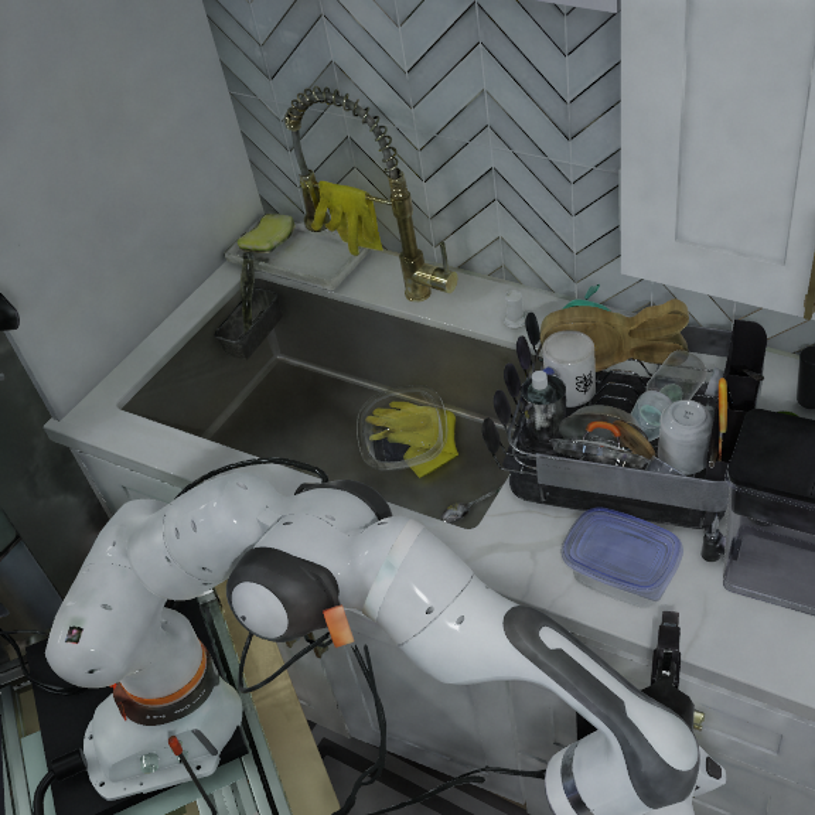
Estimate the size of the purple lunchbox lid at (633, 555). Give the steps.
Actual size ≈ 16.4 cm
Opposite edges: (568, 529), (676, 572)
Apparent size = √((676 − 568)² + (572 − 529)²) = 116 px
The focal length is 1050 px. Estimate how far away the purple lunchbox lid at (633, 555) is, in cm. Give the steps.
Depth = focal length × actual size ÷ apparent size = 1050 × 16.4 ÷ 116 = 148.4 cm
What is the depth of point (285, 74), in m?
1.888
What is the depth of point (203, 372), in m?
2.033
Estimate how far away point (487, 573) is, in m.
1.546
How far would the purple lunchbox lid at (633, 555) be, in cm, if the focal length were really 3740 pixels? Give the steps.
Depth = focal length × actual size ÷ apparent size = 3740 × 16.4 ÷ 116 = 528.8 cm
